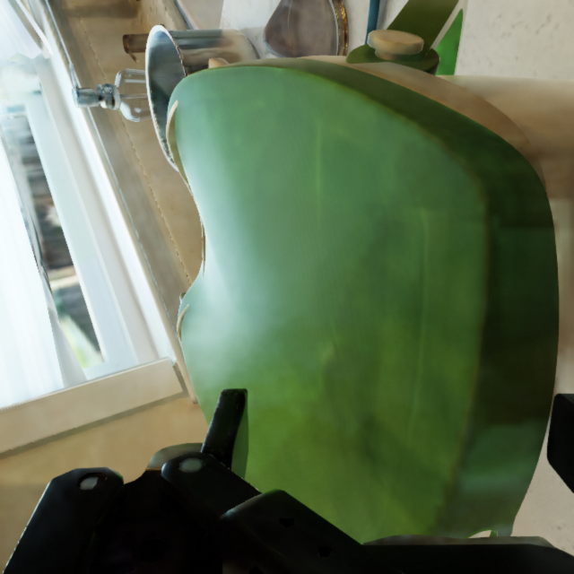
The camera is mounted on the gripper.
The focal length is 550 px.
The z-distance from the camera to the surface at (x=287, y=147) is 7.1 inches.
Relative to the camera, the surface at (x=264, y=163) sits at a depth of 7.7 inches.
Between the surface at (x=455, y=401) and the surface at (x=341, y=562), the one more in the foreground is the surface at (x=341, y=562).
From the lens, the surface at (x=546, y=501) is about 17.0 inches away.
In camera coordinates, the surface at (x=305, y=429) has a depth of 8.8 inches.
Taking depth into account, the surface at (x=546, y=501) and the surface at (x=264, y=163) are 15.0 inches apart.
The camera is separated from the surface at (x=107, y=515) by 3.9 inches.
